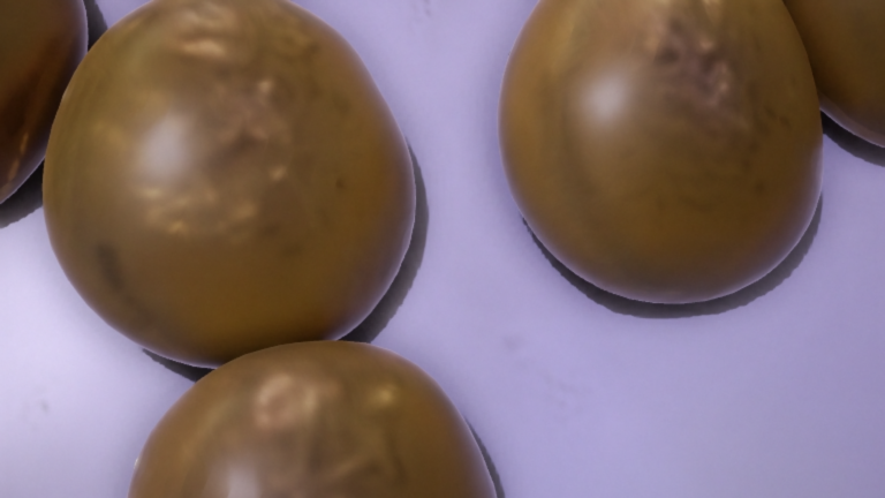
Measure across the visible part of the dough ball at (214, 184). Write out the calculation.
Real span ≈ 6.3 cm
Opposite edges: (42, 184), (414, 184)
Apparent span = 414 - 42 = 372 px
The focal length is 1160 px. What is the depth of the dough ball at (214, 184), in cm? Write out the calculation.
Depth = focal length · real span / apparent span = 1160 · 6.3 / 372 = 19.6 cm
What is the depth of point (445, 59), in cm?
23.0
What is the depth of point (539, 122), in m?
0.198
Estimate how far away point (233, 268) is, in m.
0.185
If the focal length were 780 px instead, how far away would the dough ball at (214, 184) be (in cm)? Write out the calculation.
Depth = focal length · real span / apparent span = 780 · 6.3 / 372 = 13.2 cm
